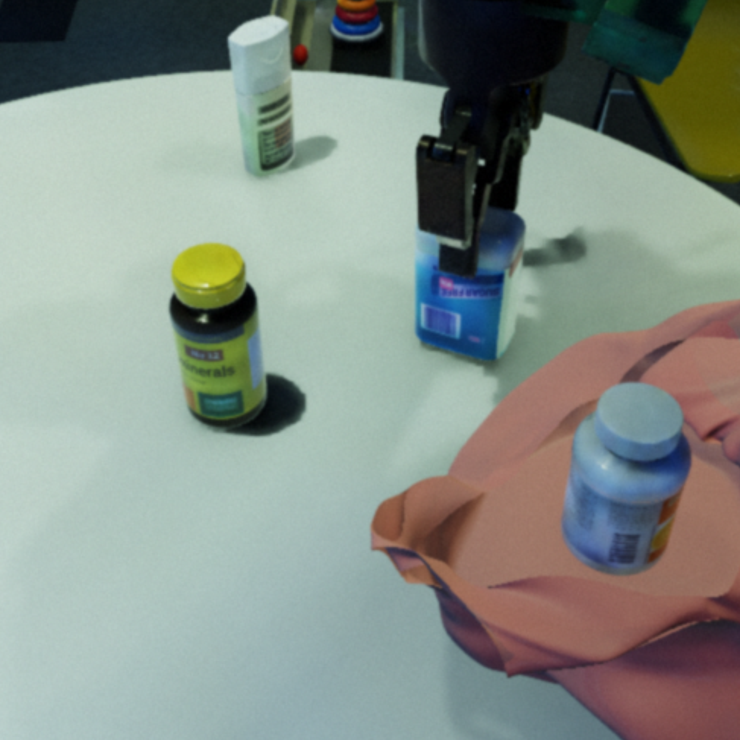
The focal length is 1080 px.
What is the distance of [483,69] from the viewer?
0.52m

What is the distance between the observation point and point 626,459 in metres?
0.52

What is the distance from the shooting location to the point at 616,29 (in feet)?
1.52

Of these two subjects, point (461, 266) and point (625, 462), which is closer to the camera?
point (625, 462)

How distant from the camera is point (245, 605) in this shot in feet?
1.84

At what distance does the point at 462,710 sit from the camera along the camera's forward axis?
0.52m

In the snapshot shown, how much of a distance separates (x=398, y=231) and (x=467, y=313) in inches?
5.69

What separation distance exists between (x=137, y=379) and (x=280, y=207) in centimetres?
19.6

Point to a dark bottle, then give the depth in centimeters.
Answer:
[211,360], 60.3 centimeters

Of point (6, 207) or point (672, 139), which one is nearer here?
point (6, 207)

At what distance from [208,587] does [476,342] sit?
223 millimetres

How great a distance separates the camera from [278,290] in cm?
73.6

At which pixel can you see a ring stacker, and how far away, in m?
(362,11), 2.289 m

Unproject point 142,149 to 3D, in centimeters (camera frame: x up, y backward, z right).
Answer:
(17.8, -86.1, -18.5)

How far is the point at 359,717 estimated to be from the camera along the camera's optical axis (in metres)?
0.52

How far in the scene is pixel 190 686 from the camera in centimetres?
53.0

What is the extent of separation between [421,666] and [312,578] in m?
0.07

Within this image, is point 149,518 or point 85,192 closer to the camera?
point 149,518

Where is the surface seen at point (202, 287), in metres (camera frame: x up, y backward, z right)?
(0.044, -0.573, -0.089)
